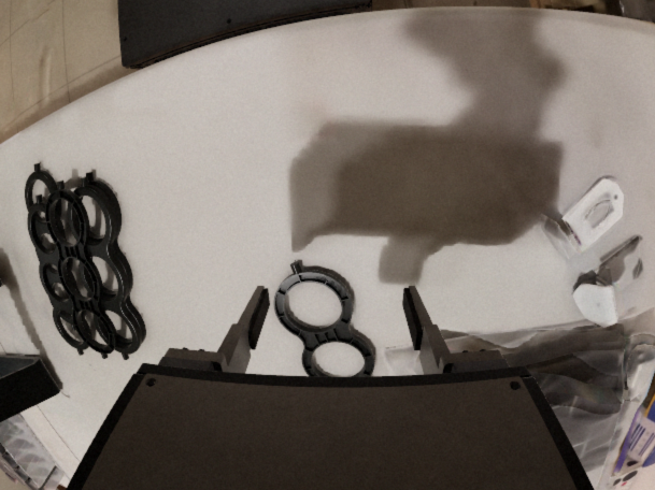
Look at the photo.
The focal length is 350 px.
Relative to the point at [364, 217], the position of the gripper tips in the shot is lower.
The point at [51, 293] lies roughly 12.5 inches from the fingertips.
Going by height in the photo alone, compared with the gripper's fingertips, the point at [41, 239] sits higher.
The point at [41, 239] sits 12.6 inches from the gripper's fingertips.
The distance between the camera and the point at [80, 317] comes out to 11.0 inches.
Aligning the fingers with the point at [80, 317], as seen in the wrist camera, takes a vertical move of 2.6 inches down.
